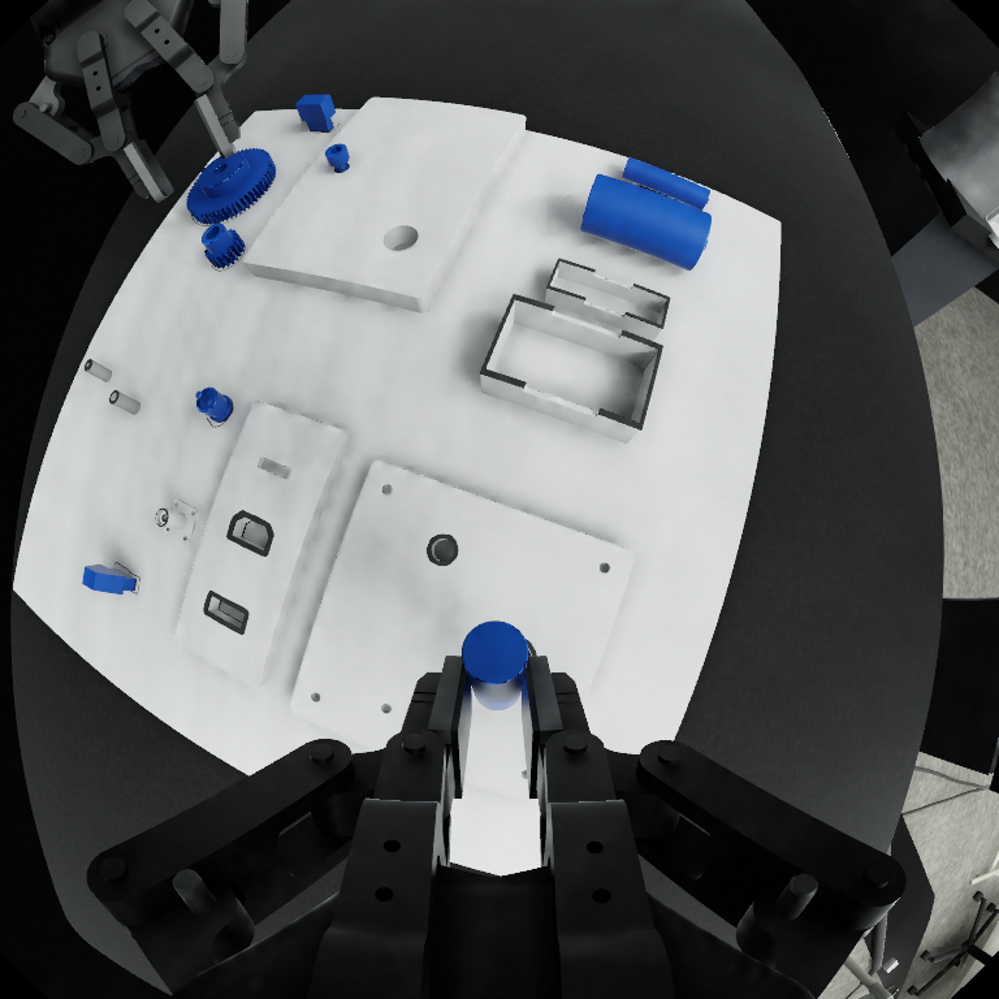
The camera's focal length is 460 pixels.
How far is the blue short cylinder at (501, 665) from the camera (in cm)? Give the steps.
True size ~ 1.5 cm
Edge pixels: (464, 665), (526, 665)
Apparent size = 526 - 464 = 62 px
Distance = focal length * true size / apparent size = 460 * 1.5 / 62 = 11.1 cm
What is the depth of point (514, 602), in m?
0.172
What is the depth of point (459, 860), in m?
0.162
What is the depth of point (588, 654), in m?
0.169
